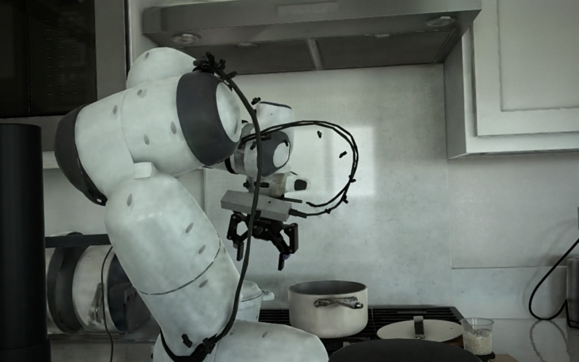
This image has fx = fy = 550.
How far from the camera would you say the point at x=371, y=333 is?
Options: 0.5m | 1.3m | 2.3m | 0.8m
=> 1.3m
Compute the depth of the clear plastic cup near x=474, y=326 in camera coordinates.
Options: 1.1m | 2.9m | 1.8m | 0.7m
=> 1.1m
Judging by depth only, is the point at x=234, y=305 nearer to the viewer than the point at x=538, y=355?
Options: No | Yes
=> Yes
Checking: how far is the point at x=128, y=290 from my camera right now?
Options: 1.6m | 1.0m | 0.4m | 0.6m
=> 1.6m
